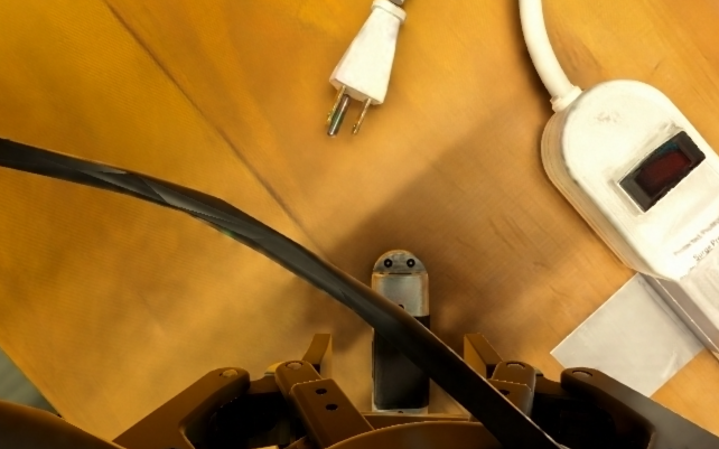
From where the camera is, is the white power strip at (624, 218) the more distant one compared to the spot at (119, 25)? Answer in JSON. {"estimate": false}
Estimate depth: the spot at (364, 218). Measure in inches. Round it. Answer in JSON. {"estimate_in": 8}
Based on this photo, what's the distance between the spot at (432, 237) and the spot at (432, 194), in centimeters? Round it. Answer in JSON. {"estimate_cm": 2}
